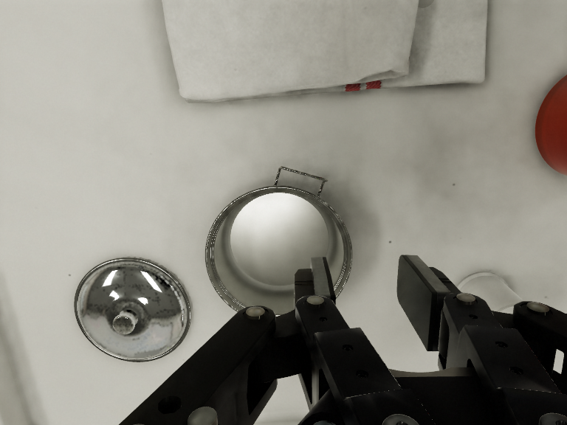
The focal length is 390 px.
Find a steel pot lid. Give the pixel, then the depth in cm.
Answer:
(152, 322), 30.7 cm

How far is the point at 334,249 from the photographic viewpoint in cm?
30.0

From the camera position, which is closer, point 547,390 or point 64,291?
point 547,390

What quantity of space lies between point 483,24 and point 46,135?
31.1 cm

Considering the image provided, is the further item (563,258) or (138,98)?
(563,258)

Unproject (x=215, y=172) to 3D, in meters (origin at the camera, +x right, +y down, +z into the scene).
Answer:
(-0.050, -0.030, 0.289)

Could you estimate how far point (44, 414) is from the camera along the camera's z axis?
34.6 cm

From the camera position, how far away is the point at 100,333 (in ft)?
1.023

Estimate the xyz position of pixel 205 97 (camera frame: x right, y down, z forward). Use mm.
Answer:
(-52, -76, 259)

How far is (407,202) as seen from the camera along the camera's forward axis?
295 mm

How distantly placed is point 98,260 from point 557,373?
0.970 ft

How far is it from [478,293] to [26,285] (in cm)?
35.0

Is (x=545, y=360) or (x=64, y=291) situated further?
(x=64, y=291)

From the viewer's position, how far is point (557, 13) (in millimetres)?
263

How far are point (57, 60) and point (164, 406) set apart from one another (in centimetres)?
27.1

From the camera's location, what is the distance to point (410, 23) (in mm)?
236

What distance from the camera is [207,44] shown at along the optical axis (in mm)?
251

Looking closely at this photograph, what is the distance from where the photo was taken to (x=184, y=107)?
27.7 cm
